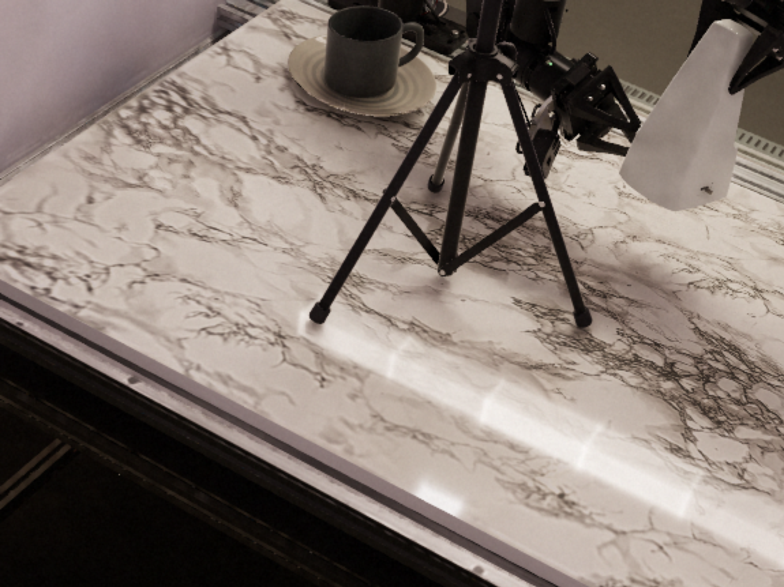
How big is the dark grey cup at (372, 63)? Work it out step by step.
Actual size ≈ 12.0 cm
Opposite edges: (370, 97), (377, 8)
Size in the image = √((377 - 370)² + (97 - 8)²) = 89 px
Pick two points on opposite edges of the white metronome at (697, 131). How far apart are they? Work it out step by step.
Actual size ≈ 20.5 cm
Opposite edges: (661, 205), (748, 31)
Size in the image = √((748 - 661)² + (205 - 31)²) = 195 px
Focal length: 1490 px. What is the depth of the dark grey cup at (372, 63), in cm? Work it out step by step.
Depth = focal length · actual size / size in the image = 1490 · 12.0 / 89 = 200.9 cm
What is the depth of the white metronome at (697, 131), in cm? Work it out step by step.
Depth = focal length · actual size / size in the image = 1490 · 20.5 / 195 = 156.6 cm
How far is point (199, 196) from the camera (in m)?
1.72
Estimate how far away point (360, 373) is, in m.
1.54
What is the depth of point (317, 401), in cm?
149.7
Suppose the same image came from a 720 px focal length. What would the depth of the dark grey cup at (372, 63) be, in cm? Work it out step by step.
Depth = focal length · actual size / size in the image = 720 · 12.0 / 89 = 97.1 cm
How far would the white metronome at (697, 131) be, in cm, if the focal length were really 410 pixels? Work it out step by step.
Depth = focal length · actual size / size in the image = 410 · 20.5 / 195 = 43.1 cm
